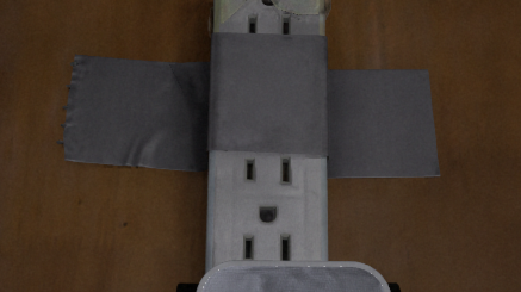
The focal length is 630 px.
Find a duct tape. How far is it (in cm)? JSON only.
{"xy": [308, 98], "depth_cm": 22.8}
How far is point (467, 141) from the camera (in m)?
0.256
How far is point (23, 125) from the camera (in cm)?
25.7
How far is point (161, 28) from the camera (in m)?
0.268
